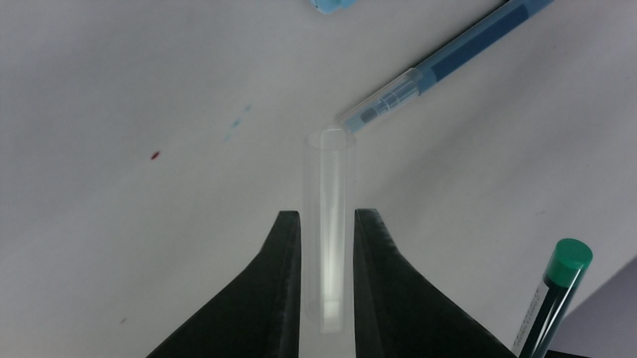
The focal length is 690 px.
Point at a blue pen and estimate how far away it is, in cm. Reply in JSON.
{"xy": [479, 35], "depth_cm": 29.4}
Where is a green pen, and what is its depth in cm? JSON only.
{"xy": [568, 280], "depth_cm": 20.9}
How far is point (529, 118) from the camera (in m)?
0.394
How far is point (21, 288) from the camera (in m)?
0.234
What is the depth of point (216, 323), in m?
0.114
